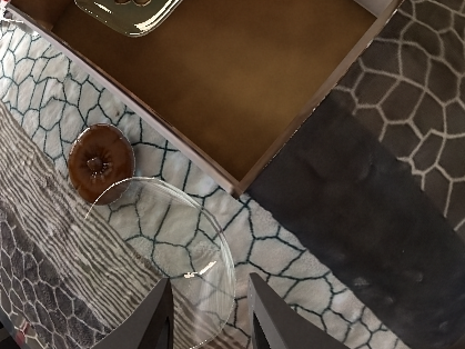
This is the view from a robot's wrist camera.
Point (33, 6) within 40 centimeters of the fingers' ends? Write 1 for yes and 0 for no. 1
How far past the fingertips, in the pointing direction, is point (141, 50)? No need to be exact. It's 16 centimeters.
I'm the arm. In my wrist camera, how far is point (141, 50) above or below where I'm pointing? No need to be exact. A correction of 9 centimeters up.
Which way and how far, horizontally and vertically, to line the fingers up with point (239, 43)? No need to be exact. Adjust 2 centimeters to the right and 9 centimeters up.
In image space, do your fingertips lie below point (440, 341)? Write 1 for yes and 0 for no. 0.
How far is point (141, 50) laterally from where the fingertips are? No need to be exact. From here, 5 centimeters to the left.
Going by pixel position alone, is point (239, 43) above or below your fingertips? In the photo, point (239, 43) is above the fingertips.
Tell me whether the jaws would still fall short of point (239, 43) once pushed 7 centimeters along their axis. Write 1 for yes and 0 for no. 1
